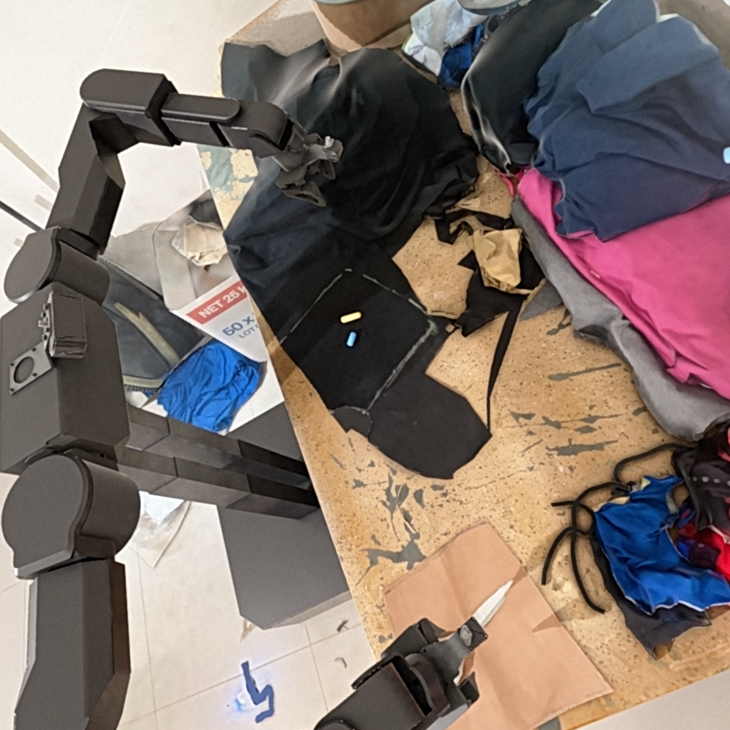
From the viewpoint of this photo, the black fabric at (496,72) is eight hundred eighty millimetres away.
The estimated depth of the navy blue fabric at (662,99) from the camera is six hundred ninety-five millimetres.
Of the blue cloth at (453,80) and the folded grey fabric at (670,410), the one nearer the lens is the folded grey fabric.
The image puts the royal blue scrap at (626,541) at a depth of six hundred eighty-nine millimetres.
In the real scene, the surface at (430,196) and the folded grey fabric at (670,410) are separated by five hundred seventy-seven millimetres, point to point.
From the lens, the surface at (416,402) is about eight hundred ninety-three millimetres away.
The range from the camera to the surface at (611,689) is six hundred sixty-seven millimetres.
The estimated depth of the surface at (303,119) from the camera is one thousand one hundred twenty-one millimetres.
